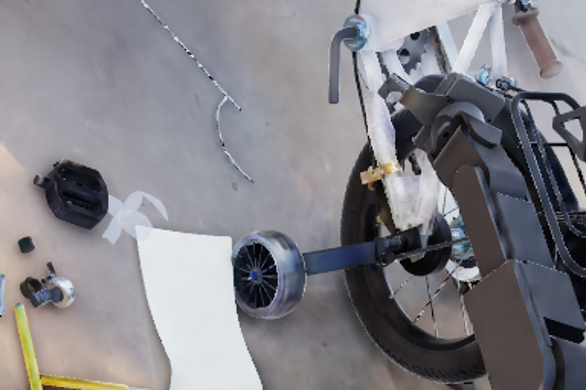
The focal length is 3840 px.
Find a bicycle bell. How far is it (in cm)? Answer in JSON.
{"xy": [64, 288], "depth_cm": 430.0}
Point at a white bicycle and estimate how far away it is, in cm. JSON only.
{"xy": [412, 12], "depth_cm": 461.3}
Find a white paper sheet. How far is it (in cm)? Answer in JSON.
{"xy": [206, 320], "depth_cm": 446.9}
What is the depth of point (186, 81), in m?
4.68
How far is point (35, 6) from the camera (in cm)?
456.5
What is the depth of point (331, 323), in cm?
463.3
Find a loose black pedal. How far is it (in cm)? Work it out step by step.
Pixel: (81, 197)
Edges: (56, 162), (97, 225)
Size in pixels = √((97 - 56)² + (225 - 162)²) = 75 px
Actual size ≈ 8.7 cm
Depth = focal length × actual size / size in pixels = 3840 × 8.7 / 75 = 445.4 cm
